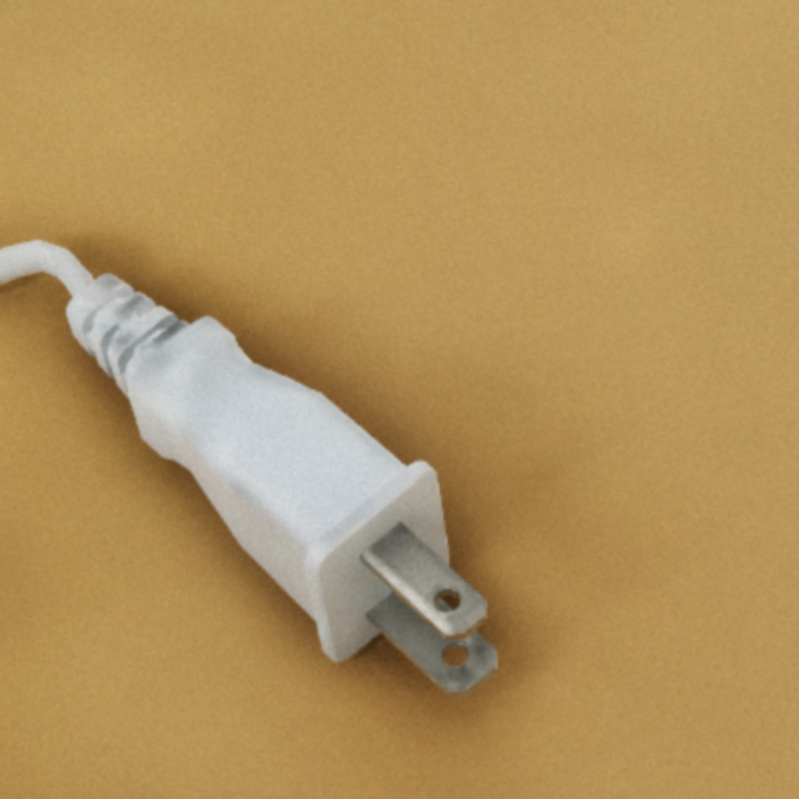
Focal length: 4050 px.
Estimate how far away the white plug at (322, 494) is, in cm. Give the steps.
Real size ≈ 6.2 cm
Edges: (161, 305), (483, 683)
Size in the image = √((483 - 161)² + (683 - 305)²) = 497 px
Depth = focal length × real size / size in the image = 4050 × 6.2 / 497 = 50.5 cm
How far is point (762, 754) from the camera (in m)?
0.483
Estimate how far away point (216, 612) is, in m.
0.489
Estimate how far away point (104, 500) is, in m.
0.495
